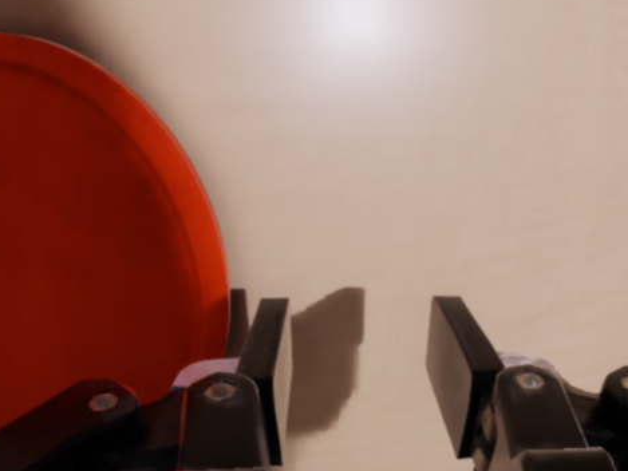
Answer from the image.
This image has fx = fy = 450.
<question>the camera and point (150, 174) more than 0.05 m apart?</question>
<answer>Yes</answer>
